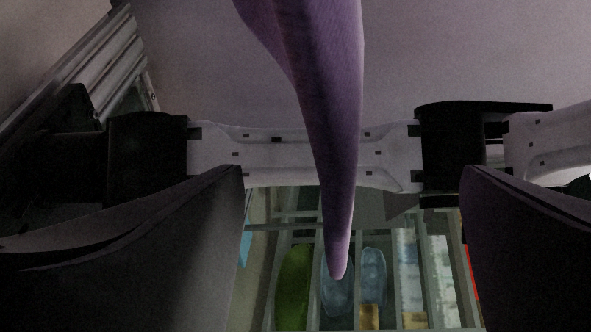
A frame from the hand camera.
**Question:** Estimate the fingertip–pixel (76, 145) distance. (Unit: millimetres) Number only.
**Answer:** 391

